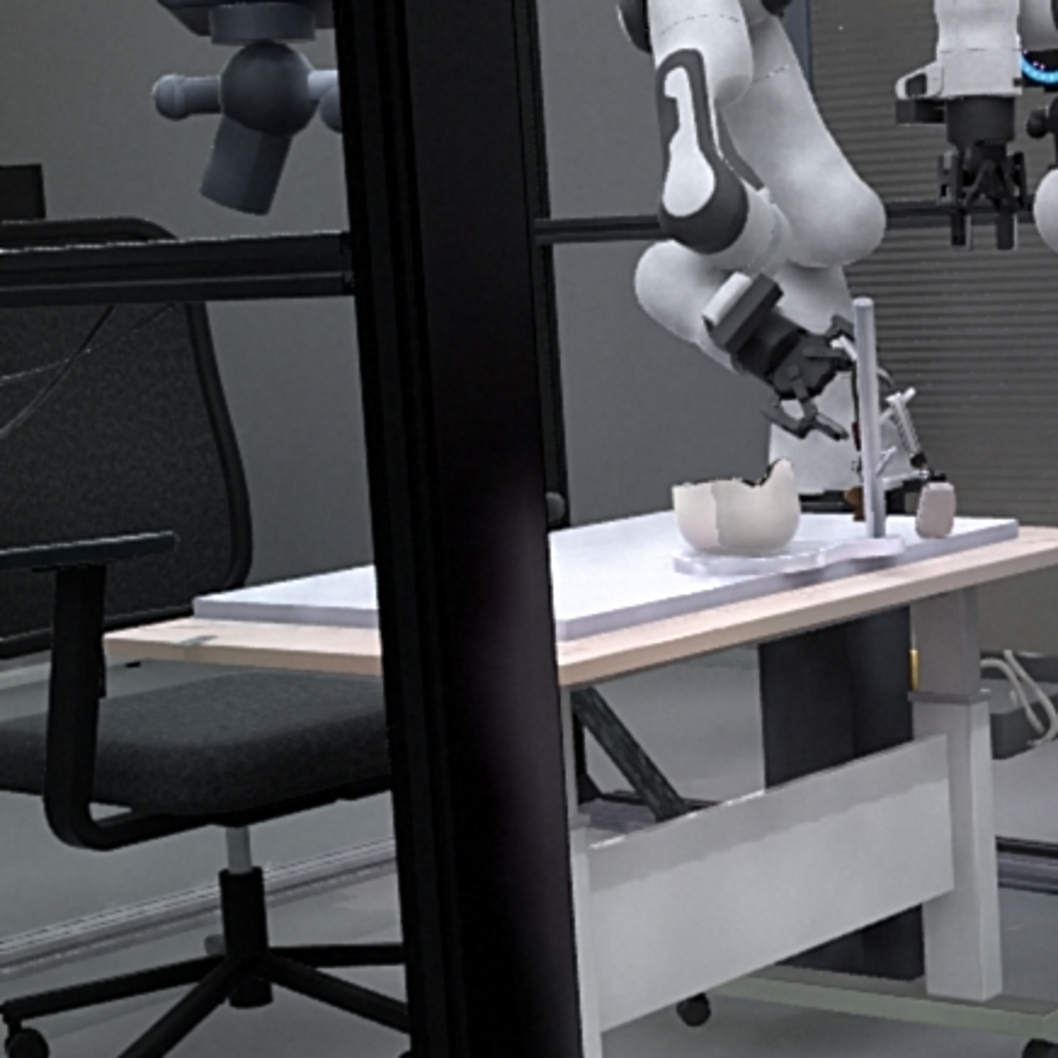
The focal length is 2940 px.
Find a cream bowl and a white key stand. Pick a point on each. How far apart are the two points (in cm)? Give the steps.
Cream bowl: pixel (741, 513), depth ≈ 293.1 cm
White key stand: pixel (879, 539), depth ≈ 304.5 cm
Gap across the image ≈ 14.4 cm
Depth gap = 304.5 − 293.1 = 11.4 cm
Distance = √(gap across the image² + depth gap²) = √(14.4² + 11.4²) = 18.4 cm
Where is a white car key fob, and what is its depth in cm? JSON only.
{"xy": [930, 527], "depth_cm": 315.1}
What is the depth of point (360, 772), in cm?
338.3
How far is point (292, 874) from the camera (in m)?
4.40
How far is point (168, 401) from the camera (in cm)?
376.9
